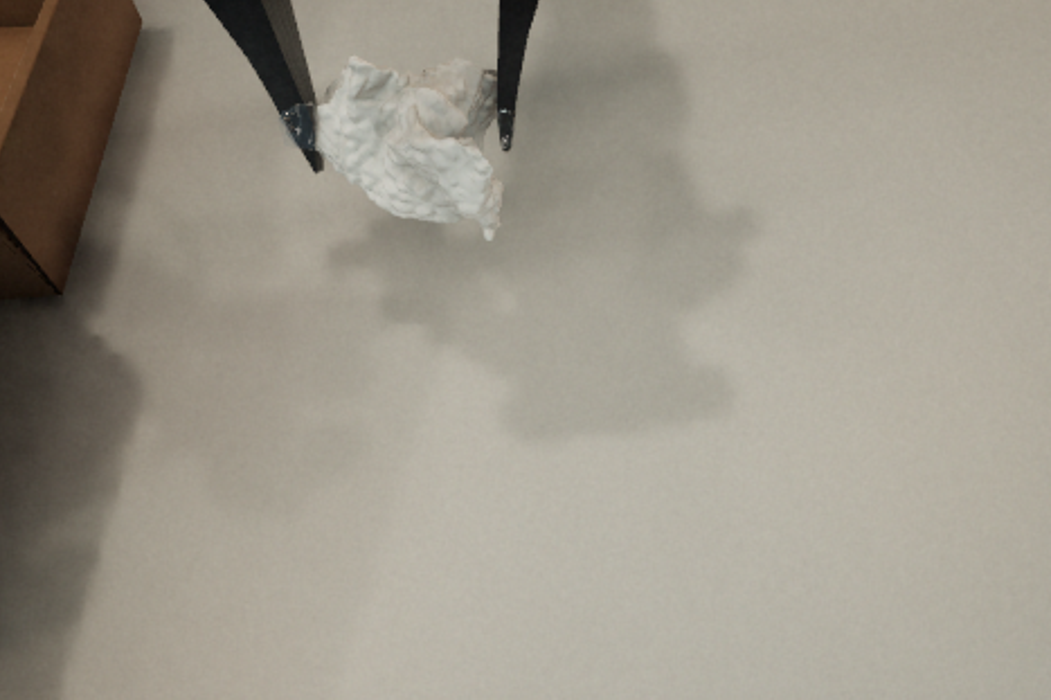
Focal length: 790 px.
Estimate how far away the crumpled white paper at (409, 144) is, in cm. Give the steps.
Real span ≈ 4.5 cm
Opposite edges: (408, 218), (411, 72)
Span in pixels = √((411 - 408)² + (218 - 72)²) = 146 px
Depth = focal length × real span / span in pixels = 790 × 4.5 / 146 = 24.3 cm
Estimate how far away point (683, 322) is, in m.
0.331
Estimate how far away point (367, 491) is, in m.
0.277
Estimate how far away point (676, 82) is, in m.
0.428
